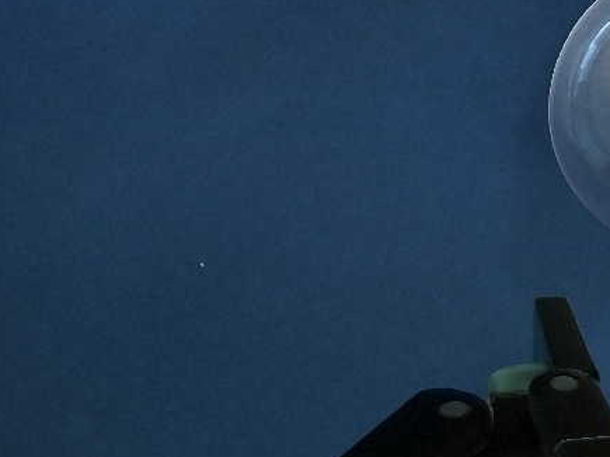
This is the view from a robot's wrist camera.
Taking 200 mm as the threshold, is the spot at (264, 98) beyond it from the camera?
Yes
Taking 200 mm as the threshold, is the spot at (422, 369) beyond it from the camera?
Yes
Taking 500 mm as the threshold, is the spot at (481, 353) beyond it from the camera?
No
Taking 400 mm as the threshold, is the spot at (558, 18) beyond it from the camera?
No
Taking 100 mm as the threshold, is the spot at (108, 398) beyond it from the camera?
Yes
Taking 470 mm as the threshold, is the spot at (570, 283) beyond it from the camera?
No
